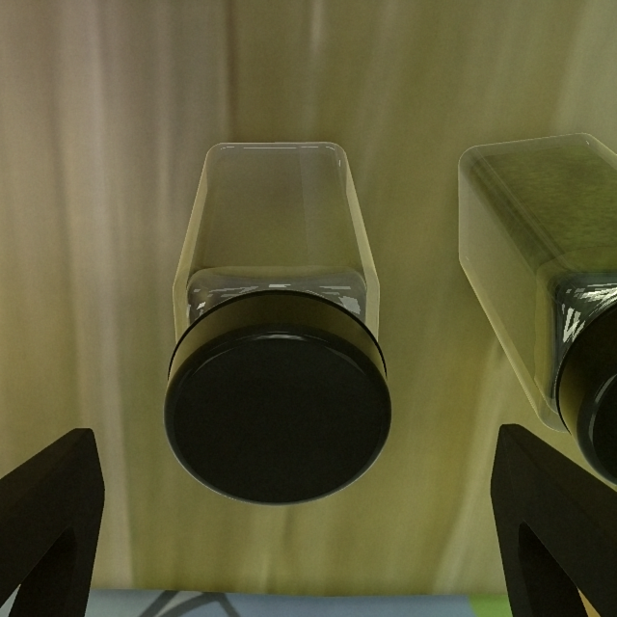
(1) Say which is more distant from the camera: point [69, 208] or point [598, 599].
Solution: point [69, 208]
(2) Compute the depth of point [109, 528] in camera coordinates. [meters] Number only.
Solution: 0.293
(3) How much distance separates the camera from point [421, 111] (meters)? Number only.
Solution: 0.212
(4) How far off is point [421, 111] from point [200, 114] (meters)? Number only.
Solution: 0.065
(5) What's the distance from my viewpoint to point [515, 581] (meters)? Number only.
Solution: 0.103
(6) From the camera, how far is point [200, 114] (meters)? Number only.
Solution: 0.210
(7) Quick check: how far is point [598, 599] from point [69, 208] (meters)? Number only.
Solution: 0.190
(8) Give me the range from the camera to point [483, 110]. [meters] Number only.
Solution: 0.213
